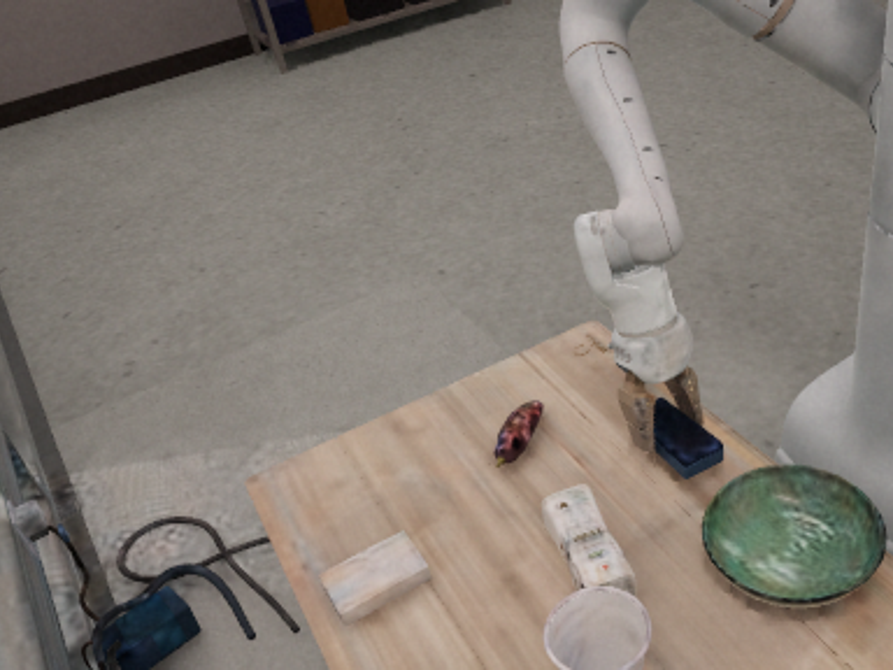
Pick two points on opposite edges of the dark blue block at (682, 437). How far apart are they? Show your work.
Actual span ≈ 6.5 cm
Endpoints: (666, 460), (695, 421)
Apparent span = √((695 − 666)² + (460 − 421)²) = 49 px
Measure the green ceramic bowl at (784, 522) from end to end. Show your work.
Actual span ≈ 20.3 cm
Endpoints: (702, 535), (886, 535)
Apparent span = 886 − 702 = 184 px
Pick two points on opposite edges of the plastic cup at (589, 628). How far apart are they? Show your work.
Actual span ≈ 10.2 cm
Endpoints: (544, 628), (650, 628)
Apparent span = 650 − 544 = 106 px
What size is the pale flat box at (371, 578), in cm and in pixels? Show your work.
Actual span ≈ 11.5 cm
Endpoints: (330, 602), (418, 552)
Apparent span = √((418 − 330)² + (602 − 552)²) = 101 px
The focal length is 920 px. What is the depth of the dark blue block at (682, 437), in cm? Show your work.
Distance from the camera = focal length × actual span ÷ apparent span = 920 × 6.5 ÷ 49 = 122.0 cm
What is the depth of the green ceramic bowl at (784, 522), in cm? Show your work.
Distance from the camera = focal length × actual span ÷ apparent span = 920 × 20.3 ÷ 184 = 101.5 cm
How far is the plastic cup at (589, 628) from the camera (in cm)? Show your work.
Distance from the camera = focal length × actual span ÷ apparent span = 920 × 10.2 ÷ 106 = 88.5 cm
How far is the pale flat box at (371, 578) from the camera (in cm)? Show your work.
Distance from the camera = focal length × actual span ÷ apparent span = 920 × 11.5 ÷ 101 = 104.8 cm
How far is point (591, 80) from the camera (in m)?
1.156
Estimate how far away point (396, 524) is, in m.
1.191
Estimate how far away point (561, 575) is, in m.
1.089
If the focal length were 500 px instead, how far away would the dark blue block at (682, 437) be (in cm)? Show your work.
Distance from the camera = focal length × actual span ÷ apparent span = 500 × 6.5 ÷ 49 = 66.3 cm
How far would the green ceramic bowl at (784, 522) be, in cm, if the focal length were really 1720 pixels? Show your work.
Distance from the camera = focal length × actual span ÷ apparent span = 1720 × 20.3 ÷ 184 = 189.8 cm
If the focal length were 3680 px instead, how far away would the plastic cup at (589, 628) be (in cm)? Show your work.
Distance from the camera = focal length × actual span ÷ apparent span = 3680 × 10.2 ÷ 106 = 354.1 cm
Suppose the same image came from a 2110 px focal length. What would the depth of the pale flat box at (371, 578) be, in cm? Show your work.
Distance from the camera = focal length × actual span ÷ apparent span = 2110 × 11.5 ÷ 101 = 240.2 cm
